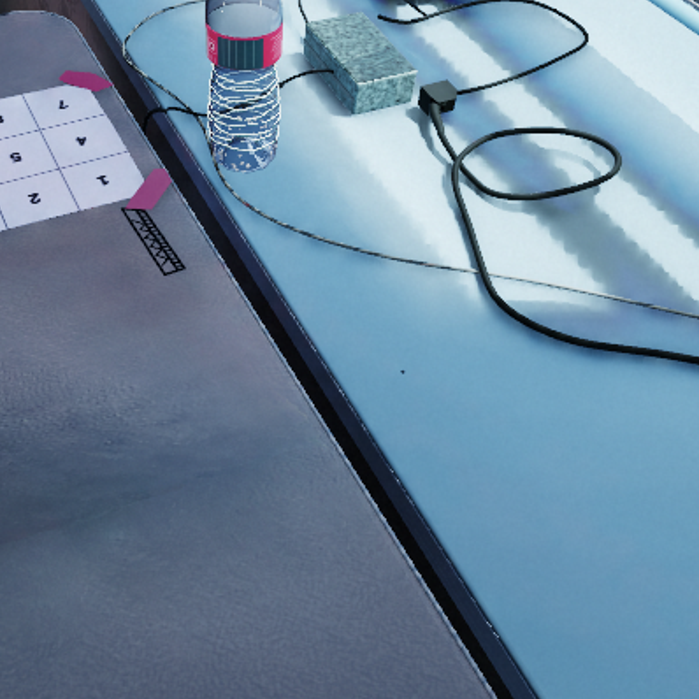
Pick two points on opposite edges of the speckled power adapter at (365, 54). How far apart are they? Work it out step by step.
Real size ≈ 7.5 cm
Edges: (329, 85), (386, 38)
Size in pixels = √((386 - 329)² + (85 - 38)²) = 74 px
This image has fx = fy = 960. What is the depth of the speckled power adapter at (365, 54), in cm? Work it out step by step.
Distance from the camera = focal length × real size / size in pixels = 960 × 7.5 / 74 = 97.3 cm
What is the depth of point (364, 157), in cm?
89.6
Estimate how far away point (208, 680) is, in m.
0.517
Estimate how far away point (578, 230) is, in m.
0.831
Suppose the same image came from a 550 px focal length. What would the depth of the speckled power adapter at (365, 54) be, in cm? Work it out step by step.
Distance from the camera = focal length × real size / size in pixels = 550 × 7.5 / 74 = 55.7 cm
